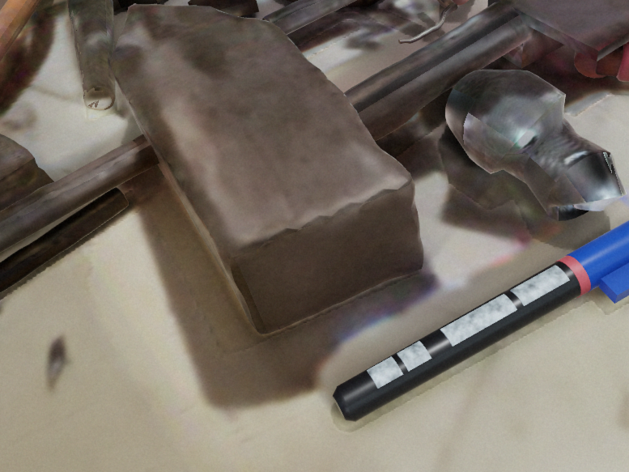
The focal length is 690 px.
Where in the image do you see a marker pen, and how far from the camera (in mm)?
[458, 348], 252 mm

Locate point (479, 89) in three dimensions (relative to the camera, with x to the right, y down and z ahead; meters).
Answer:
(0.071, -0.063, 0.292)

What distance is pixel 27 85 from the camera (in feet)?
1.392

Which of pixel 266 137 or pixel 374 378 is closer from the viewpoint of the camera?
pixel 374 378

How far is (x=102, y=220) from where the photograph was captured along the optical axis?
334mm

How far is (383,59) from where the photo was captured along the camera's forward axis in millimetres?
382

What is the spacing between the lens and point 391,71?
0.314 m

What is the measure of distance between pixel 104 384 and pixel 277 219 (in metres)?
0.105

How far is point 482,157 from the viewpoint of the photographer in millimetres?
294

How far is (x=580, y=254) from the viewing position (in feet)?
0.864

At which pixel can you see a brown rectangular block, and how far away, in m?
[308,189], 0.255 m

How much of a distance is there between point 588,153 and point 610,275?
49 mm

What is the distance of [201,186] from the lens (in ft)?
0.868

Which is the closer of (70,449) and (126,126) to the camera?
(70,449)

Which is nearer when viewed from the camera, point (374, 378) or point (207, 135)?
point (374, 378)

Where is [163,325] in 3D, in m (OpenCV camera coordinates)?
(-0.065, 0.038, 0.298)

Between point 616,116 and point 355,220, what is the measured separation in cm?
16.0

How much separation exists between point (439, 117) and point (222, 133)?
122mm

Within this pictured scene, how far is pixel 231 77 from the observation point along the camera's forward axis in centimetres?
30.3
